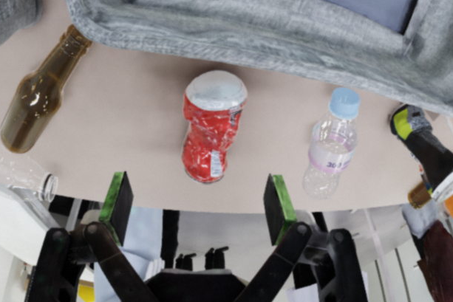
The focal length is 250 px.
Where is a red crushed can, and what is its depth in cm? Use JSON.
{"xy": [219, 90], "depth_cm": 19.8}
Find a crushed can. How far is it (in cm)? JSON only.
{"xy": [408, 126], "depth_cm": 23.1}
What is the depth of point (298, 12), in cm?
16.9
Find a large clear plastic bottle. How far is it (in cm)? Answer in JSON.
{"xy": [4, 170], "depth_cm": 27.0}
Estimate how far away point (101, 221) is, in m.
0.11
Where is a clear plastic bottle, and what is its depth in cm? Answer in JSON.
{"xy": [317, 184], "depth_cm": 29.1}
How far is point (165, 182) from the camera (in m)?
0.36
